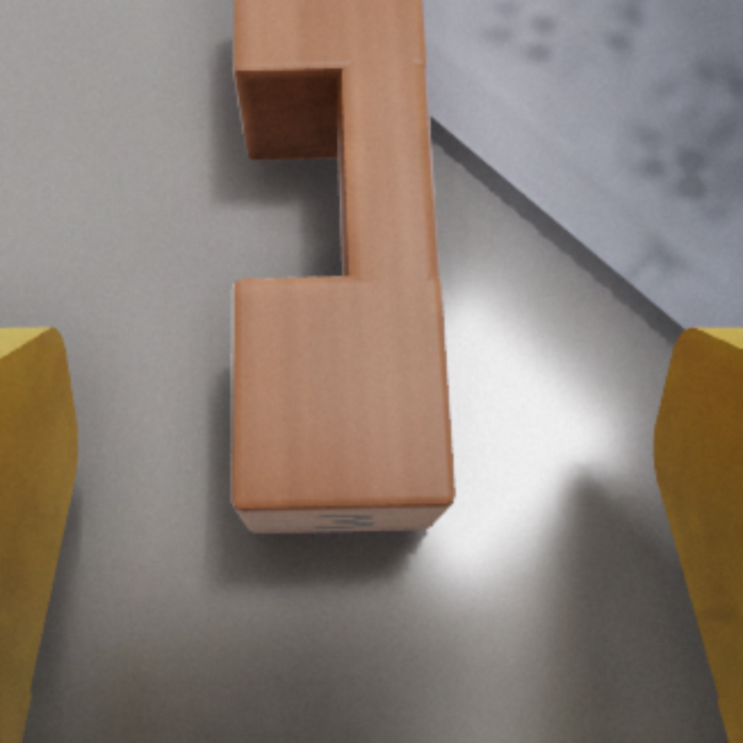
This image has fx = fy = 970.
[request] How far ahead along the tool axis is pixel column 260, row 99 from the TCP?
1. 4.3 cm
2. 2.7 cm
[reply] 2
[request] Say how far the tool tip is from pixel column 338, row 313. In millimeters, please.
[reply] 7 mm
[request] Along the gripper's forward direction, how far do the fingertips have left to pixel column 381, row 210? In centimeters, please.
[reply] 1.3 cm
